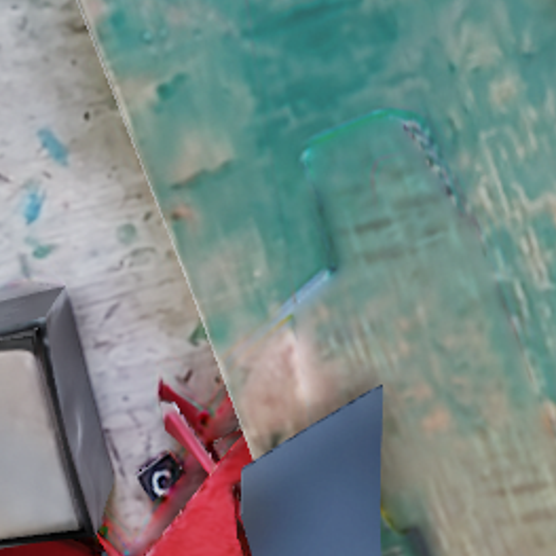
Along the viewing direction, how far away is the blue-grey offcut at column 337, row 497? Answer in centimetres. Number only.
22.5

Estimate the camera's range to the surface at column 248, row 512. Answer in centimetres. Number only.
22.1

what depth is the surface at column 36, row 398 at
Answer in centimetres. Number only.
23.1

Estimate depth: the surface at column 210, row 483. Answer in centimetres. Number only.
25.0

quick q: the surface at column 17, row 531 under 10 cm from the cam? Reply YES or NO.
NO

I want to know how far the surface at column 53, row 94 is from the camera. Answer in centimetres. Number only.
24.0

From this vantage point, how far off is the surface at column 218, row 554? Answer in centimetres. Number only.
26.4

